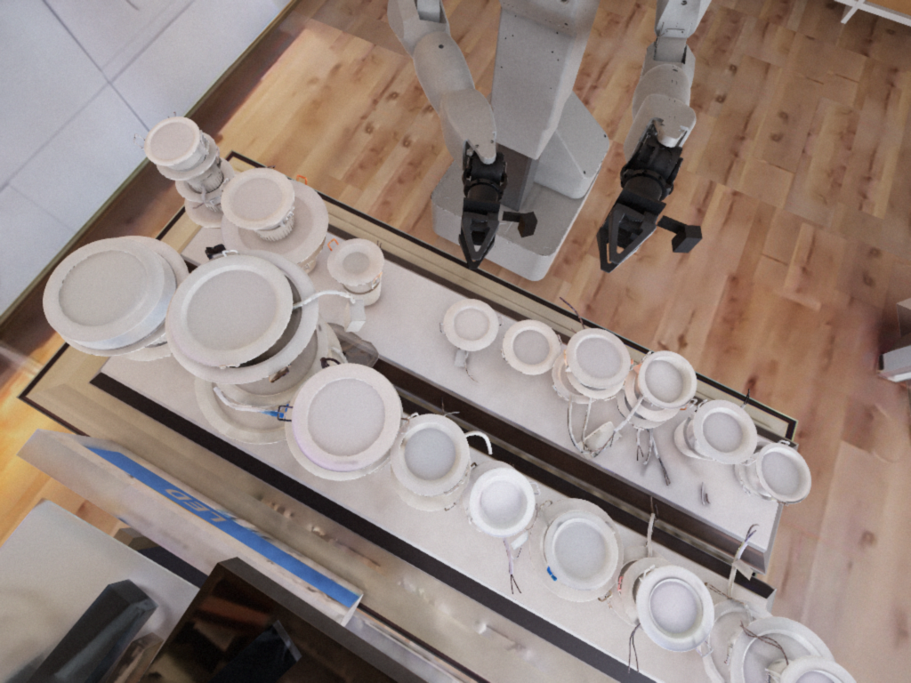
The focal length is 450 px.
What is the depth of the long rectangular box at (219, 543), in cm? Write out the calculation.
Physical size ≈ 52.9 cm
Endpoints: (34, 432), (348, 621)
Size in the image = √((348 − 34)² + (621 − 432)²) = 366 px
Depth = focal length × physical size ÷ size in the image = 450 × 52.9 ÷ 366 = 65.0 cm
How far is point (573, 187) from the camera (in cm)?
159.9
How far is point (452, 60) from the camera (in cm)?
90.2
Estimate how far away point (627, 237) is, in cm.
70.9
